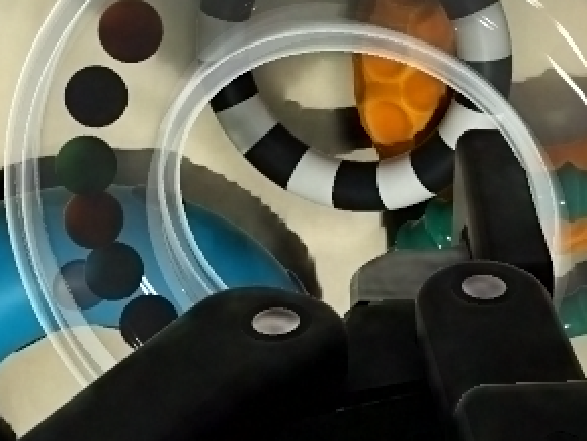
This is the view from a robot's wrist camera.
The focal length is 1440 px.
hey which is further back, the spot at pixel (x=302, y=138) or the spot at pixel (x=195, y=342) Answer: The spot at pixel (x=302, y=138).
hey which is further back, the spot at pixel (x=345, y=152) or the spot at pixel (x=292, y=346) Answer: The spot at pixel (x=345, y=152).
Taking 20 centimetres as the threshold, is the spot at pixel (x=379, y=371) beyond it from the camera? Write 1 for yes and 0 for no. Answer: 0
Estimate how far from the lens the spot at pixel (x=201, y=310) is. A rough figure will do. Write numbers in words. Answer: Twelve centimetres.
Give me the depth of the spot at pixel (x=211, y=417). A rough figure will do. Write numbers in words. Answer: Eleven centimetres.
